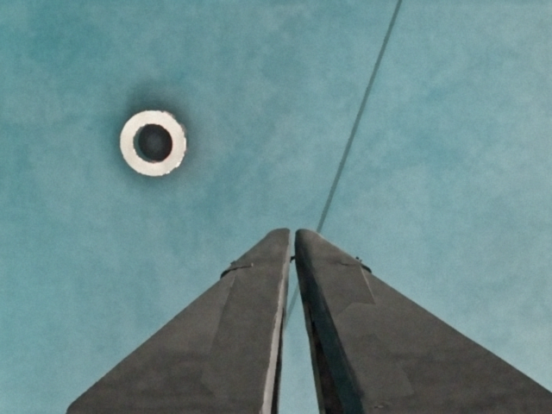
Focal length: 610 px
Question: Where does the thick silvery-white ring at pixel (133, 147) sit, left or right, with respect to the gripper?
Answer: left

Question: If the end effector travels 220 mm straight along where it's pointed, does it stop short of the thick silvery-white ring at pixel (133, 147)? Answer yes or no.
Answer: no

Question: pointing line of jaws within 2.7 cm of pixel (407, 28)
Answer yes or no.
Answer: no

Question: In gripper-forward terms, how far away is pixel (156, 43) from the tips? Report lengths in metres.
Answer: roughly 0.117 m

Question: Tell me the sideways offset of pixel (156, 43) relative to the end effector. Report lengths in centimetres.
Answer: left: 5.1 cm

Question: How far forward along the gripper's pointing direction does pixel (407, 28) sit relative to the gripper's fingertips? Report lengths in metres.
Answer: roughly 0.120 m

